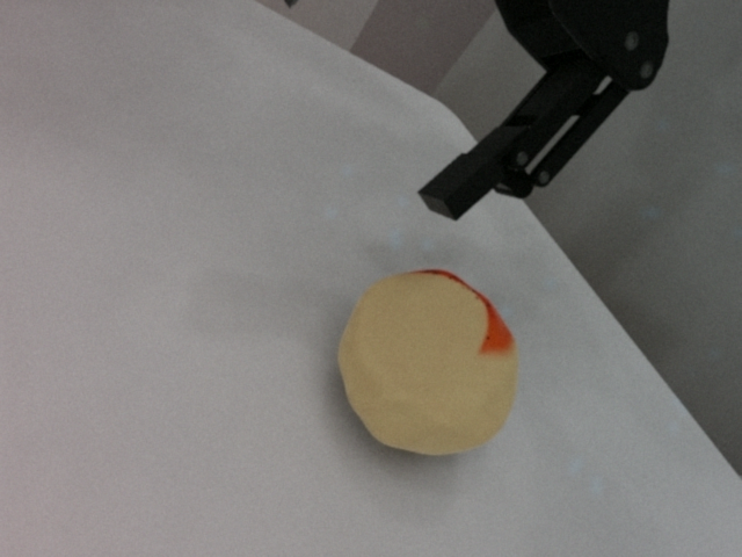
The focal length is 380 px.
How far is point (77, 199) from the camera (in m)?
0.119
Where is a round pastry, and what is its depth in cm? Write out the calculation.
Pixel: (397, 341)
Opposite edges: (428, 269), (428, 454)
Apparent size = 454 - 269 = 185 px
Actual size ~ 5.5 cm
Distance = focal length * actual size / apparent size = 380 * 5.5 / 185 = 11.3 cm
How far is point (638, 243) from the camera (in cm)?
44.4
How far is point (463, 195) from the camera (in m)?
0.109
